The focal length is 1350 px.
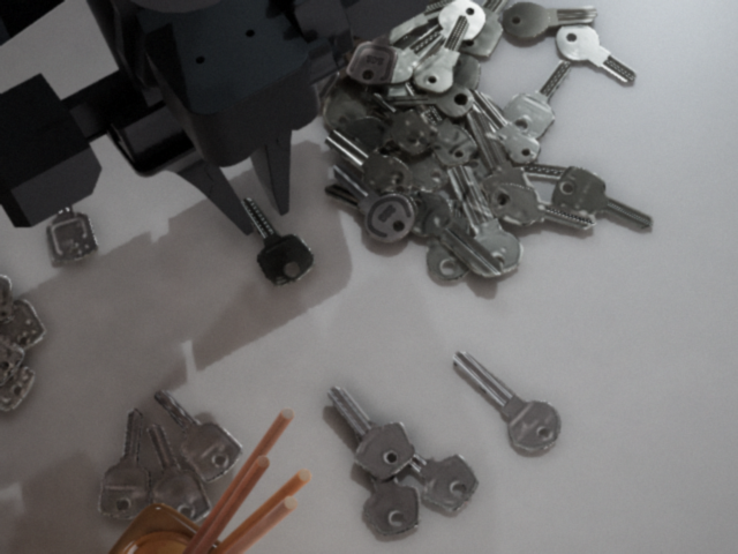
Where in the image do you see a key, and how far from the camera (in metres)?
(271, 257), 0.599 metres

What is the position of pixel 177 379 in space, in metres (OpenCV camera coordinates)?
(-0.082, 0.044, 0.581)

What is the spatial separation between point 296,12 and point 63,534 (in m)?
0.238

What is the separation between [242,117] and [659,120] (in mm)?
241

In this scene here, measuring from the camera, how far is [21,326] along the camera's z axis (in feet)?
1.930

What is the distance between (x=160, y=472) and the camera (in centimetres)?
56.5

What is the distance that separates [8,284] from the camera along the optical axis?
1.947ft

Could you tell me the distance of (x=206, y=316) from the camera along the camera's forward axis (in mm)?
591

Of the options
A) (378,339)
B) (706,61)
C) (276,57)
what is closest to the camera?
(276,57)

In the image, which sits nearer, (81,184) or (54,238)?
(81,184)

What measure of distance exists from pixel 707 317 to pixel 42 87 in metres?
0.295

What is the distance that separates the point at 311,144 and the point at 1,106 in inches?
6.04

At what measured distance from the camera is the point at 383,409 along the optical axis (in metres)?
0.574

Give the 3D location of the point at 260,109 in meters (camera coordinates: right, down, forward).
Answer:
(-0.037, -0.058, 0.466)

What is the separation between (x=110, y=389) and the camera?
1.900 ft

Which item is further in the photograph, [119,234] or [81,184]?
[119,234]

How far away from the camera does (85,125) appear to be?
0.525m

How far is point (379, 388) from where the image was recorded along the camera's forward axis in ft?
1.895
